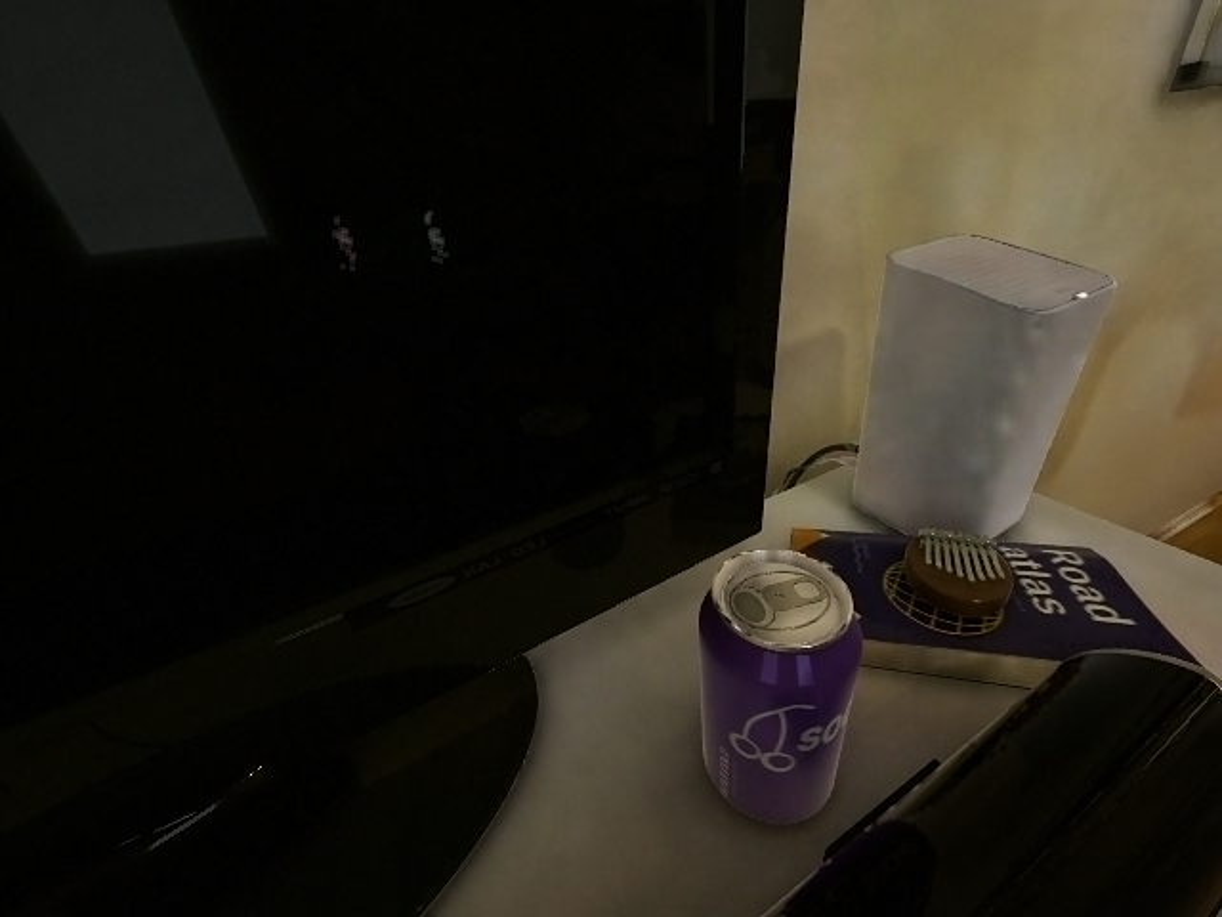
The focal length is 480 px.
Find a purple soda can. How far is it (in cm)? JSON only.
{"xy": [747, 639], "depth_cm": 17.8}
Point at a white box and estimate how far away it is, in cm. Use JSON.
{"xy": [997, 377], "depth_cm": 29.1}
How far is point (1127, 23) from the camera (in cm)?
48.4
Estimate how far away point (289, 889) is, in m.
0.221
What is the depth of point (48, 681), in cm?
17.7
